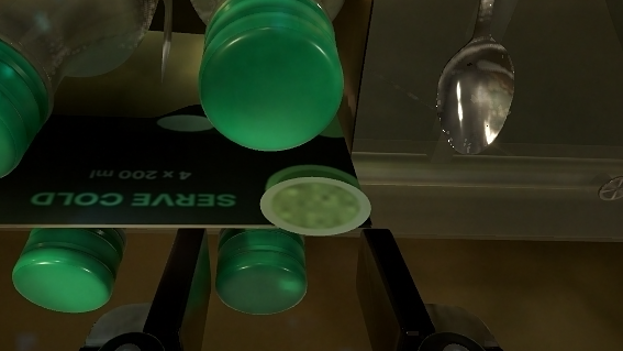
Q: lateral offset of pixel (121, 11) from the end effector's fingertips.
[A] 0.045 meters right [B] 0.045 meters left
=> [B] 0.045 meters left
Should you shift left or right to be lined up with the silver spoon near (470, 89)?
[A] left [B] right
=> [B] right
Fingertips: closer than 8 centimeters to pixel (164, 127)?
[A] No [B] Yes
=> [B] Yes
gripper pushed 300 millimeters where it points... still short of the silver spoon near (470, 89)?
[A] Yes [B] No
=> [B] No
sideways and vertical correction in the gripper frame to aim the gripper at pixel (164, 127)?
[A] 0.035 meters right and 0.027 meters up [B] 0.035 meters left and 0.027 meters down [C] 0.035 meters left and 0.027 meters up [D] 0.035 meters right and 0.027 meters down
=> [C] 0.035 meters left and 0.027 meters up
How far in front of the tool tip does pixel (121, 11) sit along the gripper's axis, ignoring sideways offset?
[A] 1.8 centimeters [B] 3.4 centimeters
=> [B] 3.4 centimeters
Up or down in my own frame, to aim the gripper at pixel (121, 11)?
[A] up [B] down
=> [A] up
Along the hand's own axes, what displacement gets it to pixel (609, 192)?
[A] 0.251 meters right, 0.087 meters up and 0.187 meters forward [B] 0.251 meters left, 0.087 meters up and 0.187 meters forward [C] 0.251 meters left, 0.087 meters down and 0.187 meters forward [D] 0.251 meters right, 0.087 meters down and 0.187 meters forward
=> [D] 0.251 meters right, 0.087 meters down and 0.187 meters forward
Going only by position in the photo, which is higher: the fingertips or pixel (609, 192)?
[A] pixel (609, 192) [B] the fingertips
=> [A] pixel (609, 192)
